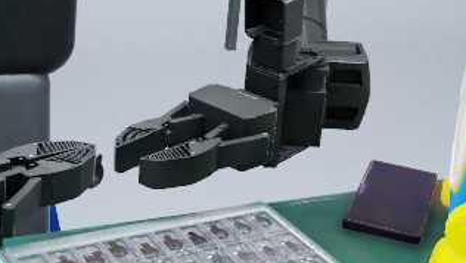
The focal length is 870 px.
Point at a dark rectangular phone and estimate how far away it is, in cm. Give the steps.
Position in the image: (384, 185)
Edges: (355, 192), (427, 210)
Size in the image = √((427 - 355)² + (210 - 192)²) = 74 px
Real size ≈ 7.8 cm
Distance = focal length · real size / size in the image = 870 · 7.8 / 74 = 91.7 cm
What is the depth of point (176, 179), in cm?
72.5
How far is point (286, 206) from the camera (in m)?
0.93
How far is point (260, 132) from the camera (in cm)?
78.2
